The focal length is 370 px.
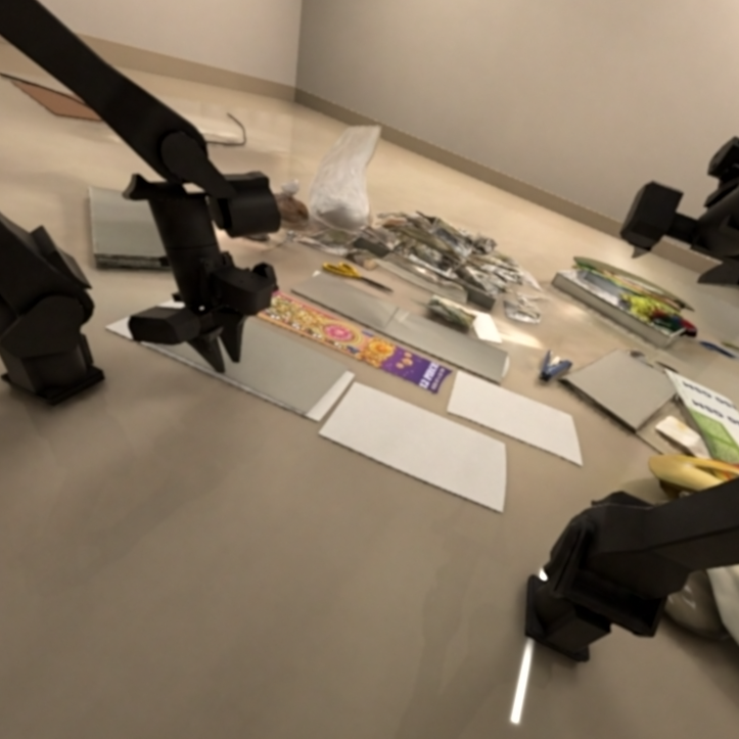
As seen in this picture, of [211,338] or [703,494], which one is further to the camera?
[211,338]

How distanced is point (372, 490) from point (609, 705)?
30.8 cm

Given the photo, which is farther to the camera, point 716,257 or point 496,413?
point 496,413

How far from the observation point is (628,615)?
0.27 meters

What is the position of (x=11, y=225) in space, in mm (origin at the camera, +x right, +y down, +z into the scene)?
(-308, -120, 378)

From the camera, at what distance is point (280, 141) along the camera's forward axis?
1970mm

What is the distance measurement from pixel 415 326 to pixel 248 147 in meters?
1.33

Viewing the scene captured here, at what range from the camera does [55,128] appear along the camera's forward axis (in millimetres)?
1220

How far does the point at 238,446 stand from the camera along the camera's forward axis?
1.472 ft

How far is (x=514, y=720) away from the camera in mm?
271

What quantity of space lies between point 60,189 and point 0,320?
2.171ft

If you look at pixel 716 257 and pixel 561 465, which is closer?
pixel 716 257

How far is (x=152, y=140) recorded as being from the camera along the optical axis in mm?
375

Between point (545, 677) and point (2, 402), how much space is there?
24.27 inches

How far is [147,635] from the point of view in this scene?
0.28m

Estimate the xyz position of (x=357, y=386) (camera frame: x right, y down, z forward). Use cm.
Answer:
(-1.1, 3.4, 58.4)

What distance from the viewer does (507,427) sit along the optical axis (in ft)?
1.92

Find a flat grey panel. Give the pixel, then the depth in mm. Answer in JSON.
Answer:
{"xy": [470, 358], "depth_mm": 735}
